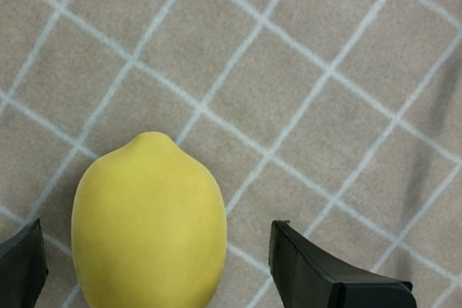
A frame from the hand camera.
Prompt: lateral delta fingertips to point column 316, row 168
(a) 76 mm to the right
(b) 76 mm to the left
Response: a

Prompt: How should I move — left/right, up/down — so the gripper aims at point column 251, row 93?
(a) 44 mm to the left, 55 mm up
(b) 44 mm to the left, 55 mm down
(c) 44 mm to the right, 55 mm up
(d) 44 mm to the right, 55 mm down
Response: c

Prompt: Please state the horizontal and vertical adjustment that aligns the gripper's axis with point column 245, row 295.
(a) 44 mm to the left, 43 mm up
(b) 44 mm to the left, 43 mm down
(c) 44 mm to the right, 43 mm up
(d) 44 mm to the right, 43 mm down
Response: d

